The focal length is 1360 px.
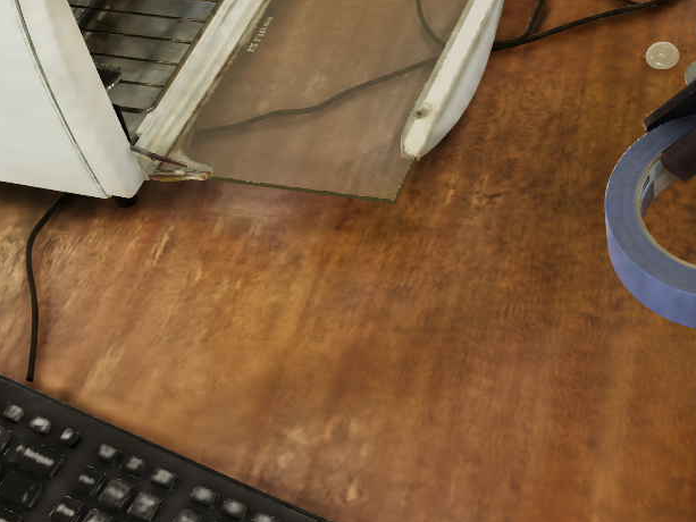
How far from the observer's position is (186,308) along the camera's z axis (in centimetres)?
81.5

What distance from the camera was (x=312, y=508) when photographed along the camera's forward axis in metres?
0.708

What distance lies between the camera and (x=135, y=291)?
832 mm

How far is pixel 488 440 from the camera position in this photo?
2.344ft

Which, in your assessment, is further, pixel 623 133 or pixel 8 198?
pixel 8 198

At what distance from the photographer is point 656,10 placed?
91.0 cm

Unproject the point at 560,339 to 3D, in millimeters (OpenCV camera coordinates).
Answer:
(117, 44, 748)

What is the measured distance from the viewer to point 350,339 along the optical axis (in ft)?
2.547

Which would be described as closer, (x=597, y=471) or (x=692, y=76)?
(x=692, y=76)

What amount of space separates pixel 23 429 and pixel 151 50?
303mm

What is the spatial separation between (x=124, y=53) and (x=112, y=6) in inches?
1.44

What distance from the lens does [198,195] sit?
87.6cm

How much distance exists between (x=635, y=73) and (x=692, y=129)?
271 mm

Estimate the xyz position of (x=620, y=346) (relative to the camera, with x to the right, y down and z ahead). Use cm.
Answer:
(14.9, 4.7, 73.7)

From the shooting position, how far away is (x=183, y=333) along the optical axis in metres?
0.803

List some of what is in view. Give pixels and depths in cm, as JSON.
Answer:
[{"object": "blue tape", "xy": [665, 279], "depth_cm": 58.0}, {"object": "wire rack", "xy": [164, 87], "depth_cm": 83.8}]

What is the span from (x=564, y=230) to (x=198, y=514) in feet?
0.891
